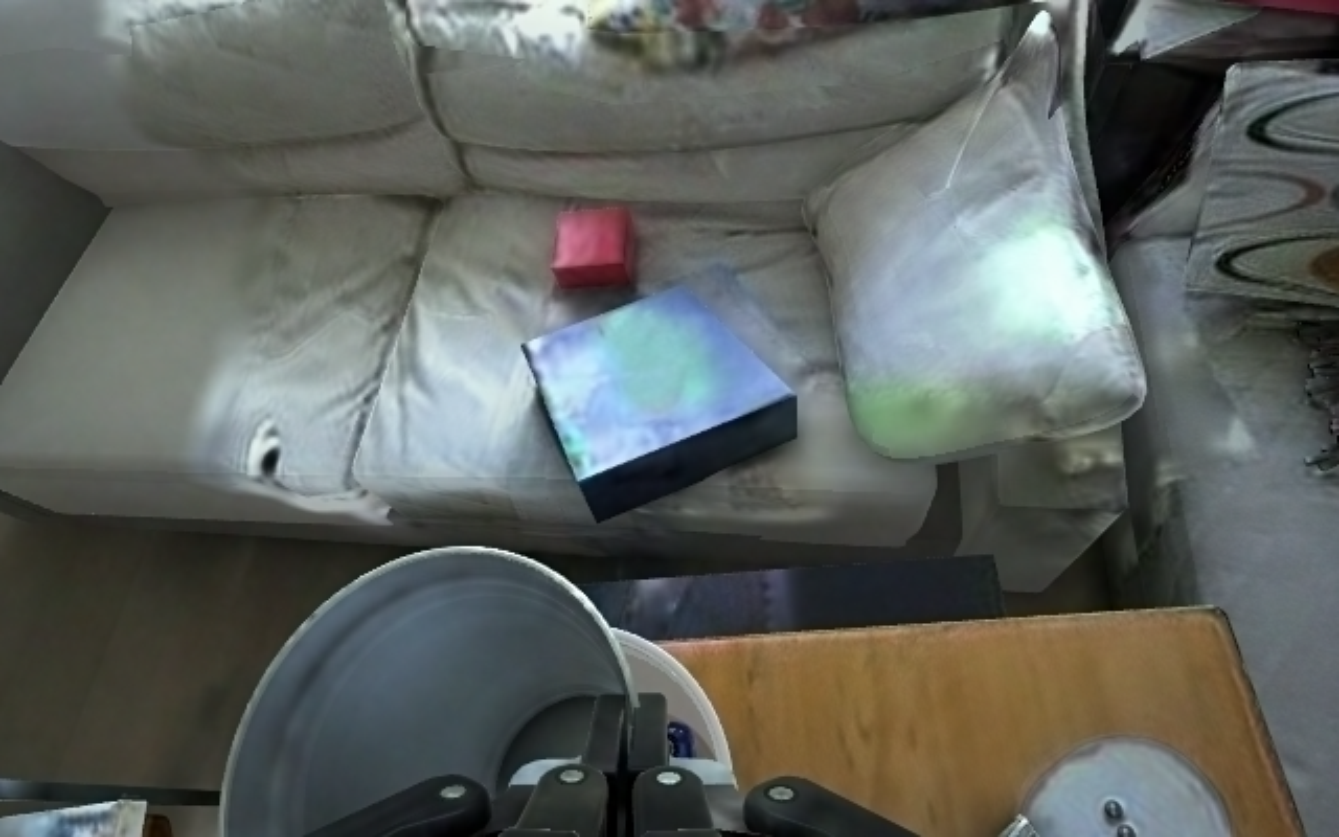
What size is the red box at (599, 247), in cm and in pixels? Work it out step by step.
True size ≈ 12.8 cm
Edge pixels: (554, 250), (633, 245)
Size in pixels = sqrt((633 - 554)^2 + (250 - 245)^2) = 79 px
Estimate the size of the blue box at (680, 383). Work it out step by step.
True size ≈ 29.0 cm
Edge pixels: (557, 435), (754, 353)
Size in pixels = sqrt((754 - 557)^2 + (435 - 353)^2) = 213 px
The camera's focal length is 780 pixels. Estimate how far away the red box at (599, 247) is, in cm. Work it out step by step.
Depth = focal length * true size / size in pixels = 780 * 12.8 / 79 = 126.4 cm
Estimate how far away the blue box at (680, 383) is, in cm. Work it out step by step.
Depth = focal length * true size / size in pixels = 780 * 29.0 / 213 = 106.2 cm
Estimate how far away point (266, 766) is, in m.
0.185
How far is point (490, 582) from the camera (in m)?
0.201
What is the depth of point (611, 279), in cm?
127.2
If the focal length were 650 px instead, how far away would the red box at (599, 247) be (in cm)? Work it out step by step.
Depth = focal length * true size / size in pixels = 650 * 12.8 / 79 = 105.3 cm
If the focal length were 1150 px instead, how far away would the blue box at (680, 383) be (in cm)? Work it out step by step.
Depth = focal length * true size / size in pixels = 1150 * 29.0 / 213 = 156.6 cm
